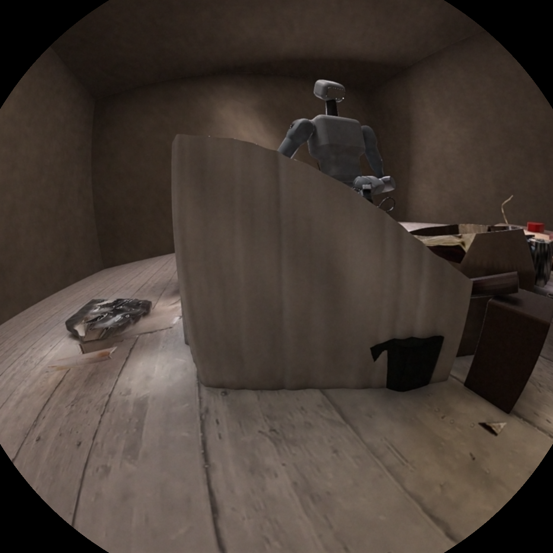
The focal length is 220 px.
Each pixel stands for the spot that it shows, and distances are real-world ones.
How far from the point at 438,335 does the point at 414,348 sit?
40 millimetres

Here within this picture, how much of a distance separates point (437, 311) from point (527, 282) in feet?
0.851

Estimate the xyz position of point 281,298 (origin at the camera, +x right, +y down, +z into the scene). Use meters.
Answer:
(0.006, 0.027, 0.271)

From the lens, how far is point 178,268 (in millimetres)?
278

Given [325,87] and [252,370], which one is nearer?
[252,370]

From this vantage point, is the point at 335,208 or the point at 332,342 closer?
the point at 335,208

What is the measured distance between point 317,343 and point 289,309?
0.058 meters

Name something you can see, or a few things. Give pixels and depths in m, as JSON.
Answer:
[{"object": "large grey panel", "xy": [308, 260], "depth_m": 0.255}, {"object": "black rag", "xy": [417, 365], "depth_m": 0.227}, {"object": "dark brown block", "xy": [517, 320], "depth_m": 0.135}, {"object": "dark brown bar", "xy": [478, 289], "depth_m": 0.193}]

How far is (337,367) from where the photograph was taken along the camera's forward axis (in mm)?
274

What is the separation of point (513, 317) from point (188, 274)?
397 mm

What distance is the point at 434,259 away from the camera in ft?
0.659

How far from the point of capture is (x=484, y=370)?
0.177 metres

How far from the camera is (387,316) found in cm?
23.8

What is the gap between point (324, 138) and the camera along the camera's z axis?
97.3 centimetres

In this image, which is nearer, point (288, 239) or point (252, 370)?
point (288, 239)

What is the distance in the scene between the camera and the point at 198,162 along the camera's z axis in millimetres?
240

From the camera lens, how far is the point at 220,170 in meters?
0.245

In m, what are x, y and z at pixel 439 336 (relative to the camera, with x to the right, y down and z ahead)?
(0.203, 0.075, 0.219)
